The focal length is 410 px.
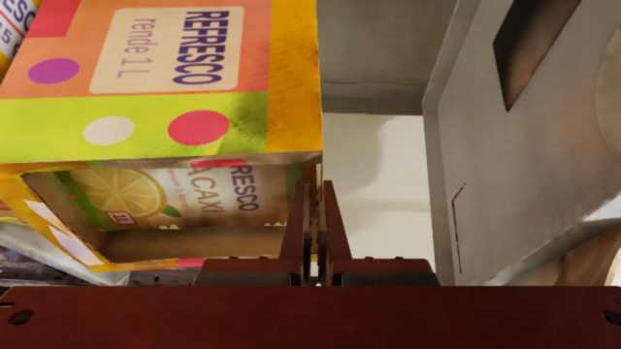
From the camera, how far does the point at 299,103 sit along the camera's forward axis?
139mm

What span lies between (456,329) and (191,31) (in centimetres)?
13.8

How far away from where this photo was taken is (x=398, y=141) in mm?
733

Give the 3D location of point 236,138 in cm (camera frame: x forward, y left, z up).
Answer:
(13.2, 2.4, 1.2)

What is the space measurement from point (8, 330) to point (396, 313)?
7.7cm

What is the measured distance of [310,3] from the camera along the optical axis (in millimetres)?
168

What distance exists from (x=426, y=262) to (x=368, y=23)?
1.464 ft

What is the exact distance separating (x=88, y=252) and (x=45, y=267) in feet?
1.376

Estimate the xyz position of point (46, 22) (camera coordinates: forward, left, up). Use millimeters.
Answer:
(161, 103, 59)

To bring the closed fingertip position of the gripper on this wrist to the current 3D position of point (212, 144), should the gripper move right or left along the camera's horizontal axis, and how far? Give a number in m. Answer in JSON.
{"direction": "left", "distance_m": 0.032}

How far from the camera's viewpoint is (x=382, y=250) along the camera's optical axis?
131.4 centimetres

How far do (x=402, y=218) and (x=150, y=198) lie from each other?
935 millimetres

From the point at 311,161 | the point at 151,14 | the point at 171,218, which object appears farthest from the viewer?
the point at 171,218

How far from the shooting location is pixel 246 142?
130 millimetres

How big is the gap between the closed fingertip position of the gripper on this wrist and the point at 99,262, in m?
0.105

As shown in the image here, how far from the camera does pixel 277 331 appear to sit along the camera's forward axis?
0.081 meters

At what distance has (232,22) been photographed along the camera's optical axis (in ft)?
0.532

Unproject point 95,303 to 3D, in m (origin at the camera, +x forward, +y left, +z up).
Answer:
(0.088, 0.046, -0.028)

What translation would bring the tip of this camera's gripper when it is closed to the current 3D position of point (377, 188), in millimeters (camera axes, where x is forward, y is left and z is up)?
(735, -147, -17)

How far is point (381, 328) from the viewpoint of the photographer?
8.2 cm

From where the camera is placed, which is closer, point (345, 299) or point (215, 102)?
point (345, 299)

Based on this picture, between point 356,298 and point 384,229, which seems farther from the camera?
point 384,229

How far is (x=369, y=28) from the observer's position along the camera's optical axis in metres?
0.508

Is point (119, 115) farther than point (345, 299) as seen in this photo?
Yes

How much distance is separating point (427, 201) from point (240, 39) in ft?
2.822

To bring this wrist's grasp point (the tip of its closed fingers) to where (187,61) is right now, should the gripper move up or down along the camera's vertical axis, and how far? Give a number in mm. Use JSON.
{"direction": "up", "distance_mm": 55}

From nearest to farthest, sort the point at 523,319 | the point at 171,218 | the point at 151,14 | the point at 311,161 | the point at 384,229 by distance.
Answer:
the point at 523,319
the point at 311,161
the point at 151,14
the point at 171,218
the point at 384,229
